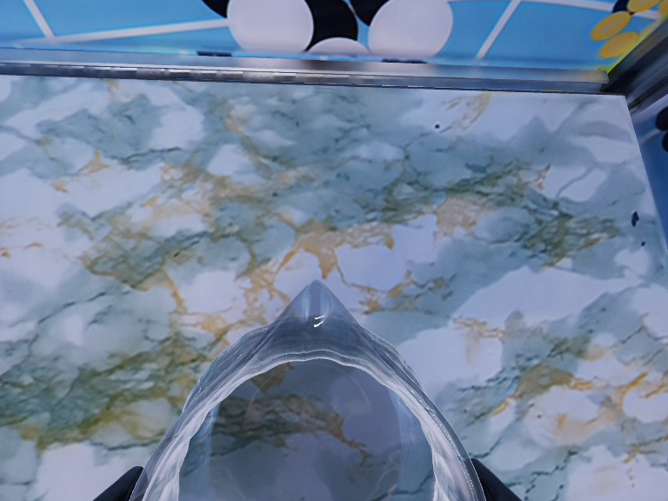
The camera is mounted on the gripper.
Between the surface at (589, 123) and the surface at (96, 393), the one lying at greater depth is the surface at (589, 123).
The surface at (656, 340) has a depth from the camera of 7 inches.
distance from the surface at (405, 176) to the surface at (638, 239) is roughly 6 inches
